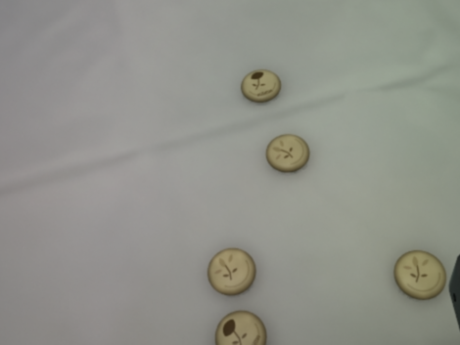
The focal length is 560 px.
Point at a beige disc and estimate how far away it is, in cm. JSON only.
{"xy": [259, 88], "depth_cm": 34.3}
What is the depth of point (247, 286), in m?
0.281
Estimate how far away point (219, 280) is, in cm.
28.3
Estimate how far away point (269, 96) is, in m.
0.340
